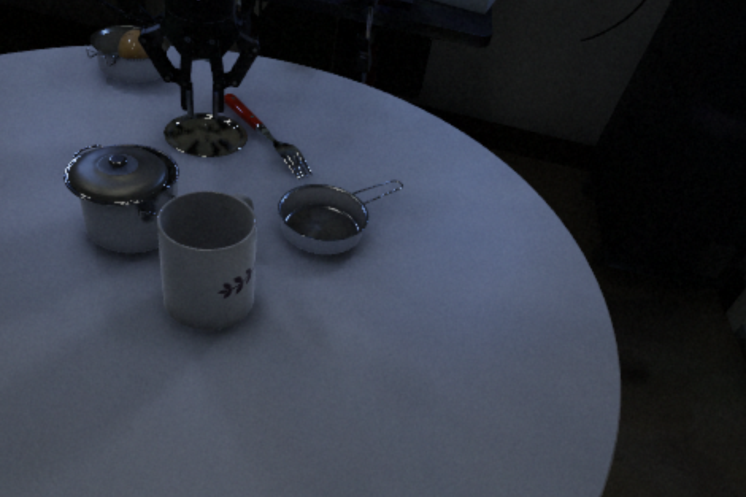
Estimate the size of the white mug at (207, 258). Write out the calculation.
True size ≈ 12.5 cm
Edges: (207, 190), (207, 330)
Apparent size = 330 - 190 = 140 px
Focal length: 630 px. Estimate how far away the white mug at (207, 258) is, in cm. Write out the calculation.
Distance = focal length · true size / apparent size = 630 · 12.5 / 140 = 56.2 cm
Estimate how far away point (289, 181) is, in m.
0.755
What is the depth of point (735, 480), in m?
1.481
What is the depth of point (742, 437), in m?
1.581
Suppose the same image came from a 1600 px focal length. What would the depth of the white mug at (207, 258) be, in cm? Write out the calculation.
Distance = focal length · true size / apparent size = 1600 · 12.5 / 140 = 142.9 cm
